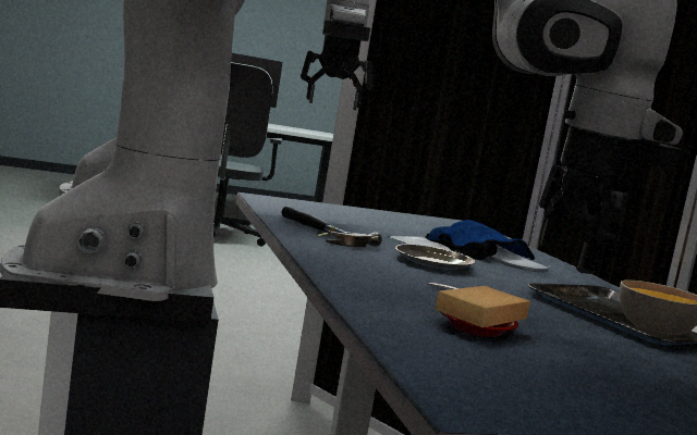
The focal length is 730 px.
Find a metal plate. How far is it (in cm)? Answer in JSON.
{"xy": [451, 258], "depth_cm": 129.2}
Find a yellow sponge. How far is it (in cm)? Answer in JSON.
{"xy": [486, 303], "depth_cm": 84.7}
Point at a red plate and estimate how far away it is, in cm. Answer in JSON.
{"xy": [498, 332], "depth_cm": 85.2}
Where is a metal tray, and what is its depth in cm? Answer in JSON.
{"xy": [600, 297], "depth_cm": 119.4}
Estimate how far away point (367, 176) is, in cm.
221.8
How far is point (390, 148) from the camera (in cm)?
215.8
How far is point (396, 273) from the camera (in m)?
1.126
